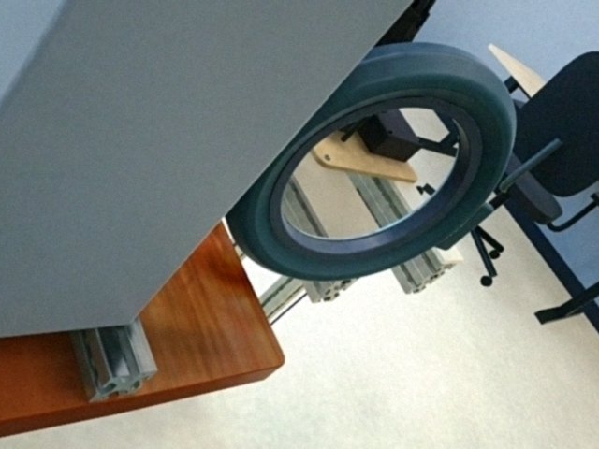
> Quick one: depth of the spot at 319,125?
35.5 centimeters
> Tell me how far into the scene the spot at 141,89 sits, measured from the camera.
24.0 centimeters
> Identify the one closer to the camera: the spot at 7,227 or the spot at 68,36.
the spot at 68,36
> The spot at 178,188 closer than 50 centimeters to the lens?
yes
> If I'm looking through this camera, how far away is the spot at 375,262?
49.7 centimeters
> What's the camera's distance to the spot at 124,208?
30.3 centimeters
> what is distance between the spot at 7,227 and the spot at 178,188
8.5 centimeters
